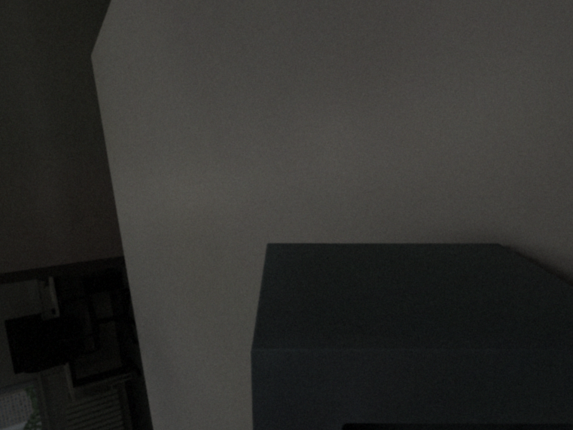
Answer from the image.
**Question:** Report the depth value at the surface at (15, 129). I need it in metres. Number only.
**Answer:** 1.214

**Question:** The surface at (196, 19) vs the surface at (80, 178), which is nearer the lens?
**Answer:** surface at (196, 19)

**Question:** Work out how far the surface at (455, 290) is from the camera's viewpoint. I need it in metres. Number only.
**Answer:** 0.120

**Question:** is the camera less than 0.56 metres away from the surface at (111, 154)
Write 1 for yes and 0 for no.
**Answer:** 0

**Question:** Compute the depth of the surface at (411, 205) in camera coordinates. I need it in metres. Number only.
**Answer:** 0.204

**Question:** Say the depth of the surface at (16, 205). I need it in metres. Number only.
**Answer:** 1.237

